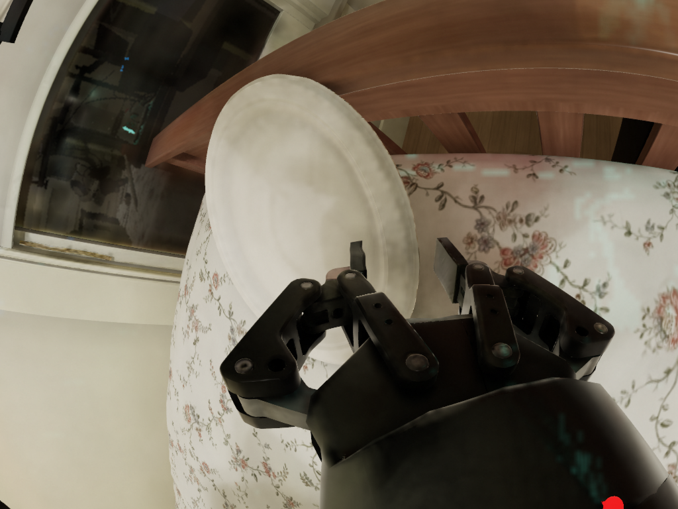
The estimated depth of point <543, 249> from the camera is 17cm.
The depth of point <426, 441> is 4cm.
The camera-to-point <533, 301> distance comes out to 11cm.
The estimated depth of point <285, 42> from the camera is 72cm.
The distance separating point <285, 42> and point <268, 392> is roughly 95cm.
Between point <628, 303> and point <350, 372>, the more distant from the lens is point <628, 303>.
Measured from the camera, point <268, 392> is 8cm away.
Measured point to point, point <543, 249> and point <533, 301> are 9cm apart.
